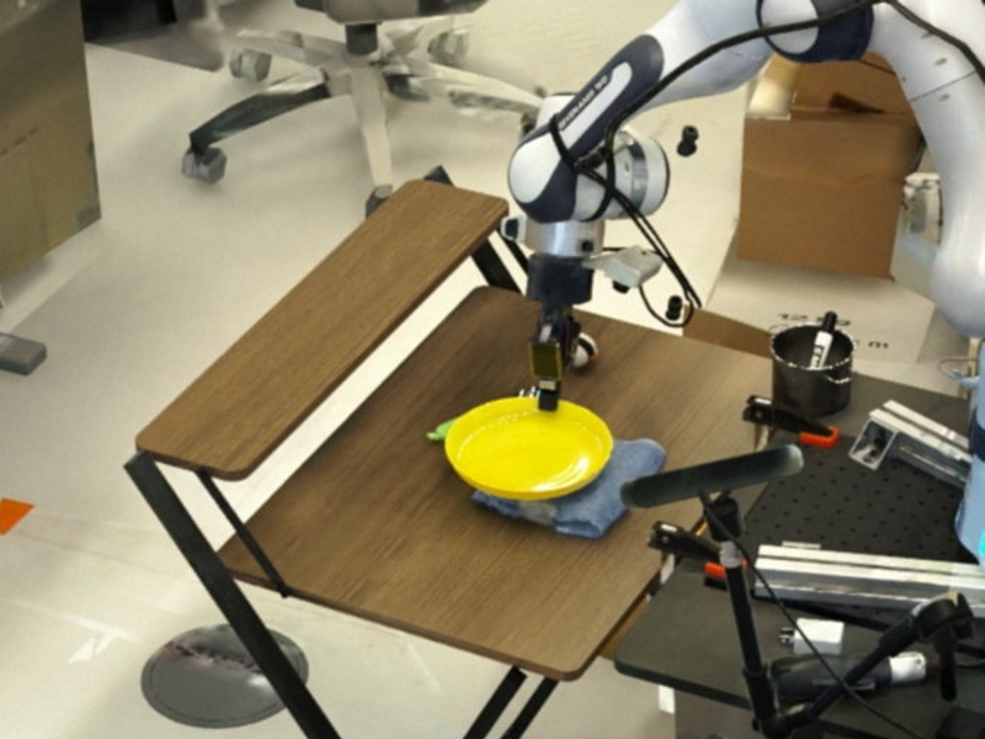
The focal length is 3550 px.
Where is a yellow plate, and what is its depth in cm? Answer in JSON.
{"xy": [514, 440], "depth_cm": 394.8}
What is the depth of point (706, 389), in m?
4.115
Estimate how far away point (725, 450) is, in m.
4.013
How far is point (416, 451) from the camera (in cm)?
403.1
